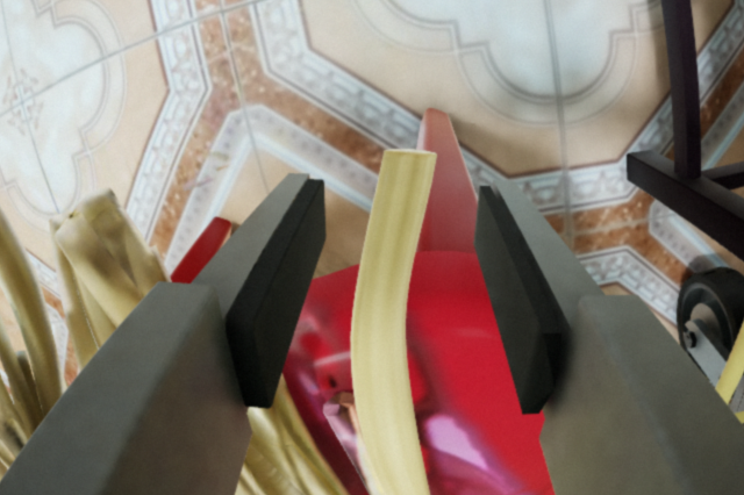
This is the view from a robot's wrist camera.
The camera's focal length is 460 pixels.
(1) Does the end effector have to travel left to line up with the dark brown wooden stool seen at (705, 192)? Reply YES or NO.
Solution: NO
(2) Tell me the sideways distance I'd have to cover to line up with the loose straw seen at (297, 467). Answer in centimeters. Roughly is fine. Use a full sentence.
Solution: For the fingers to line up with the loose straw seen at (297, 467), the hand should shift 4 cm to the left.
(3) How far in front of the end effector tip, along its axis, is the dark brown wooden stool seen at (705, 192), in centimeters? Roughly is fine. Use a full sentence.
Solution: Projected onto the approach axis, the distance from the fingertips to the dark brown wooden stool seen at (705, 192) comes to 22 cm.
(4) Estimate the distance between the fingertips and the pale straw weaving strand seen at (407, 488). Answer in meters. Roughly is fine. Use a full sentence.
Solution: The Euclidean distance from the gripper fingertips to the pale straw weaving strand seen at (407, 488) is 0.11 m.
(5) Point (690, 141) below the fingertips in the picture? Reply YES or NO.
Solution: NO.
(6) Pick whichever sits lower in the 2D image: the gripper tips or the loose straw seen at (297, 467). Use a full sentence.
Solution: In the 2D image, the loose straw seen at (297, 467) appears lower than the gripper tips.
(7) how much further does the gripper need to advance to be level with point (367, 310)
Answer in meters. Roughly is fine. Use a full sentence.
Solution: The forward offset of point (367, 310) from the gripper's fingertips along the approach axis is 0.01 m.
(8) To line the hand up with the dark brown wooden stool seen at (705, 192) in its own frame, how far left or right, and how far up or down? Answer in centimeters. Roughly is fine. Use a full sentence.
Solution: In the tool frame, pointing the fingers straight at the dark brown wooden stool seen at (705, 192) calls for a shift of 24 cm to the right and 8 cm down.
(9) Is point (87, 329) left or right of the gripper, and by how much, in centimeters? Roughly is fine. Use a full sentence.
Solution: Measured left/right from the fingertips, point (87, 329) sits 10 cm to the left.
